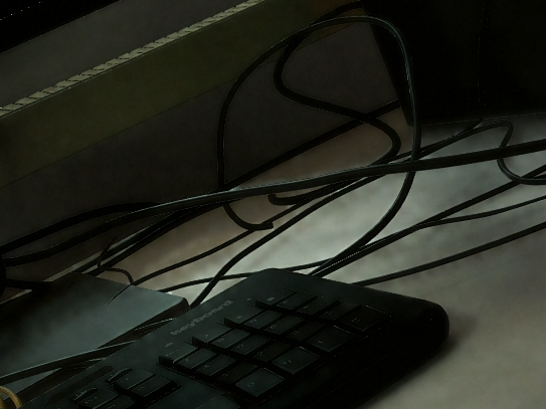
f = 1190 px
Depth estimate for the spot at pixel 383,168, please. Roughly is fine. Write numbers in words.

Sixty-eight centimetres.

Distance of the spot at pixel 303,171 from the lens? Roughly is fine. Write numbers in words.

One hundred one centimetres.

Please report the distance between the lens and the spot at pixel 423,379. Roughly is fine. Write numbers in words.

Forty-eight centimetres.

Looking at this photo, is the spot at pixel 106,89 or the spot at pixel 384,254 farther from where the picture was taken?

The spot at pixel 106,89.

Judge whether the spot at pixel 532,339 lies more than 30 centimetres away from the camera. (Y/N)

Y.

